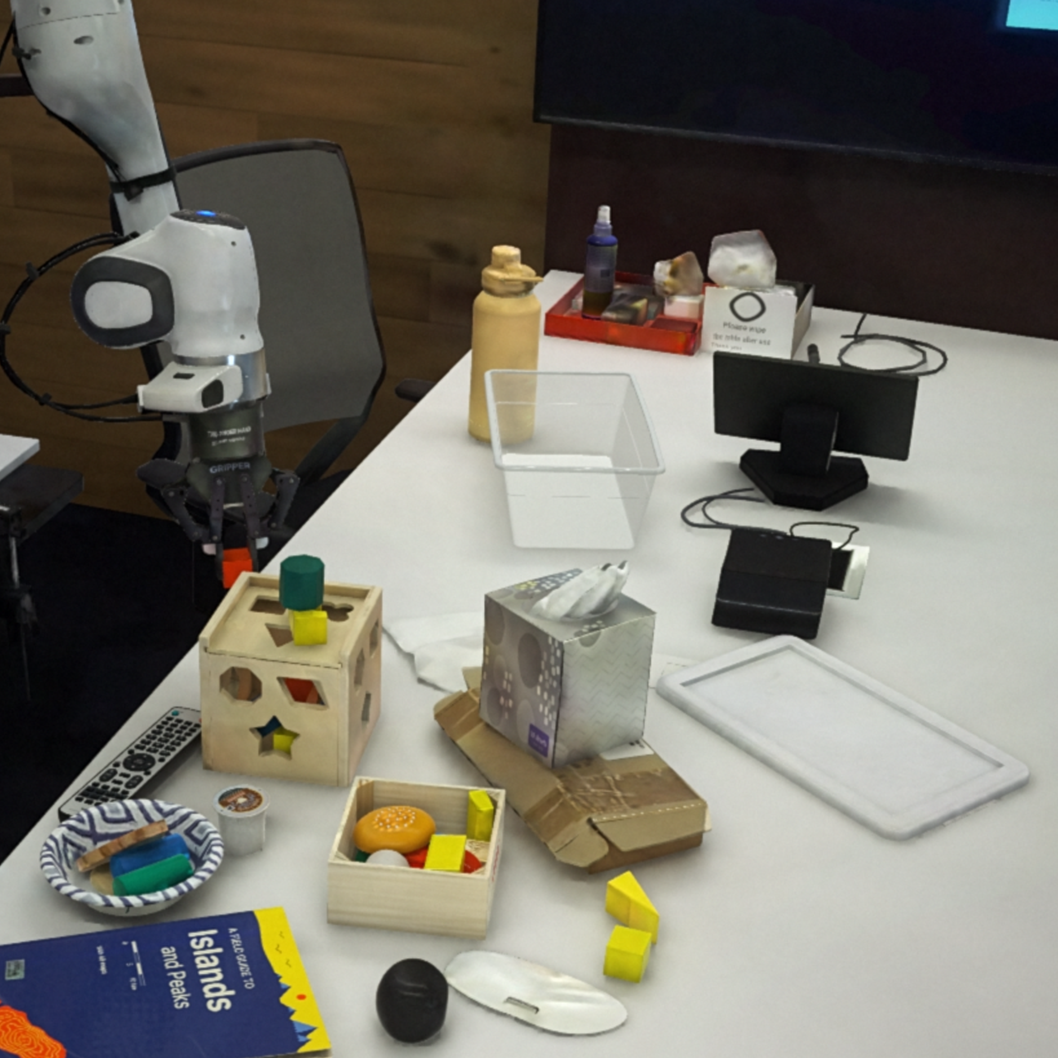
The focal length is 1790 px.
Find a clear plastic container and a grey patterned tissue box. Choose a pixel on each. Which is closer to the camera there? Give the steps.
Clear plastic container: pixel (611, 454), depth ≈ 240.3 cm
Grey patterned tissue box: pixel (545, 699), depth ≈ 157.8 cm
Depths: 157.8 < 240.3
Answer: grey patterned tissue box
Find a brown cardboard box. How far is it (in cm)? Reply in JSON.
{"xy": [620, 786], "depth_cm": 157.4}
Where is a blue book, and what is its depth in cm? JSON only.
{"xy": [93, 996], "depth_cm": 129.6}
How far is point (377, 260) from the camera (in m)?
3.574
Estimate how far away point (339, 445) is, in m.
3.045
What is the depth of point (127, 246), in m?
1.692
